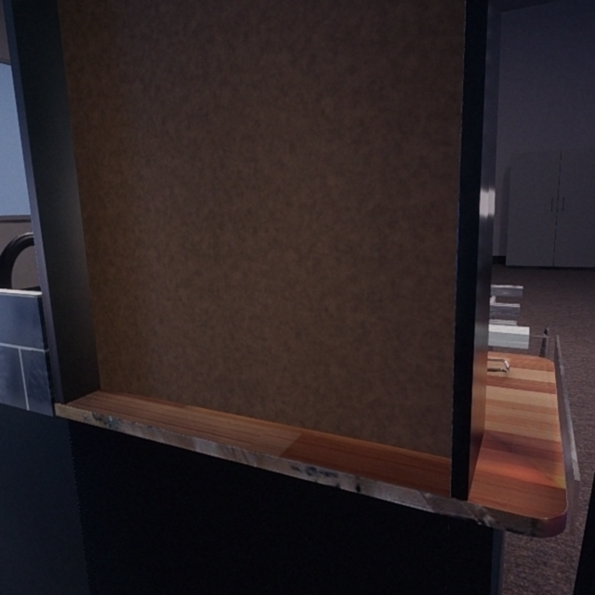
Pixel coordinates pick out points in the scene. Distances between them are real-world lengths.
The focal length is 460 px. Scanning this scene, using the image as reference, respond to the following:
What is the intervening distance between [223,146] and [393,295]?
6.30 inches

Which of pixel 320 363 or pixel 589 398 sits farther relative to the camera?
pixel 589 398

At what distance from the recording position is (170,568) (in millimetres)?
389

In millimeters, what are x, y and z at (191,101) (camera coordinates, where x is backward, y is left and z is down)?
(-337, 77, -142)

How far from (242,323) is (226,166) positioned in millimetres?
115

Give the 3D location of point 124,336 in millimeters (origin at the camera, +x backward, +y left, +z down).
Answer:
(-410, 153, 34)

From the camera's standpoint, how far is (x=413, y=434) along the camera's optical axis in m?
0.305

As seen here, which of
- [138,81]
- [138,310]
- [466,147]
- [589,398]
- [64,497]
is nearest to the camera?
[466,147]

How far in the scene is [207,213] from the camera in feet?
1.140

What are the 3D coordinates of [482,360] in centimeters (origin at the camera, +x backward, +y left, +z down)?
(-28.7, -11.5, 3.9)

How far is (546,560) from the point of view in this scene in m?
0.905

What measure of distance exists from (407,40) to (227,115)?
0.423ft

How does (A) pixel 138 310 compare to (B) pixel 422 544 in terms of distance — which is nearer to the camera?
(B) pixel 422 544

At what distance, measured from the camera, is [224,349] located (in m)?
0.363

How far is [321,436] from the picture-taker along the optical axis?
1.084 ft

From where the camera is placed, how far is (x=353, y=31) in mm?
277

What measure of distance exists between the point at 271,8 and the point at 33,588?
59.8cm

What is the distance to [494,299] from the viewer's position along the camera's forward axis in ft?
3.088

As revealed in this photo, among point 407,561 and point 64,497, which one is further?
point 64,497

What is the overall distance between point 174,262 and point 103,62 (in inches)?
6.56

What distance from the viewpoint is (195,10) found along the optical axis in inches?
12.68

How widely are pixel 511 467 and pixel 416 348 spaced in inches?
3.60

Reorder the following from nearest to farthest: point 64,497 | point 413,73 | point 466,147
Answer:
point 466,147 < point 413,73 < point 64,497
